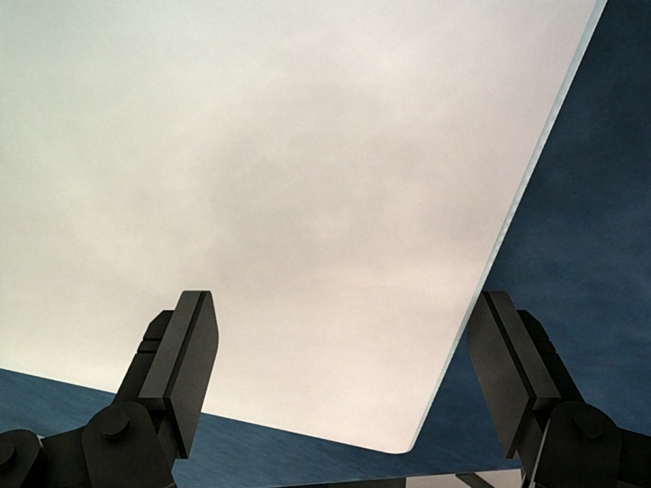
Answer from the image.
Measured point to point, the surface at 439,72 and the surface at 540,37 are 1.6 cm apart.
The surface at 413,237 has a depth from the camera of 10.8 cm.
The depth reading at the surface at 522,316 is 11.9 cm.
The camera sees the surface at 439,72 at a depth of 8.0 cm.
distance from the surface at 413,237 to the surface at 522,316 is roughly 3.8 cm
